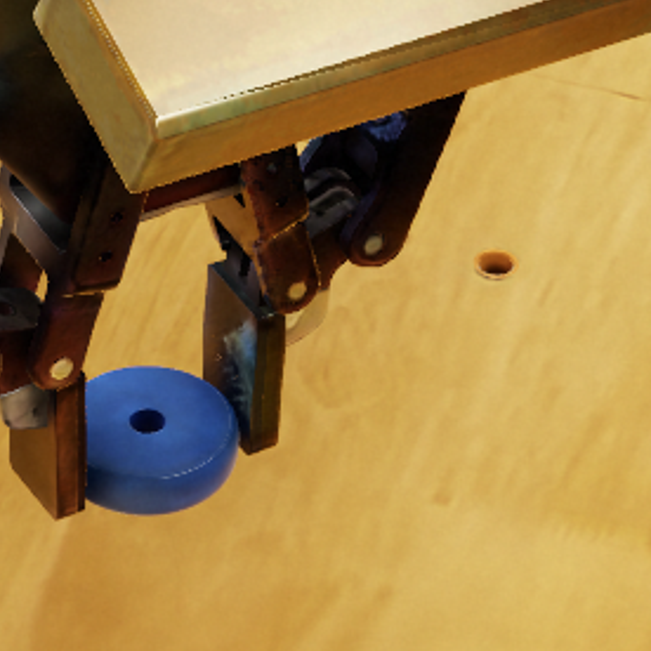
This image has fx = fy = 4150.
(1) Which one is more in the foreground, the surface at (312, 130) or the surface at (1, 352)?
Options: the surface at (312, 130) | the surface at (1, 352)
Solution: the surface at (312, 130)
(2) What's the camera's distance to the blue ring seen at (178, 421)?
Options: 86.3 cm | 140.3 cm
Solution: 86.3 cm
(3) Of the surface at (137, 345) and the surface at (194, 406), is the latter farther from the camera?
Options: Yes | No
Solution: No
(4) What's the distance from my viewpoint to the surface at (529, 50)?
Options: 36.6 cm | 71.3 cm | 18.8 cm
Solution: 71.3 cm
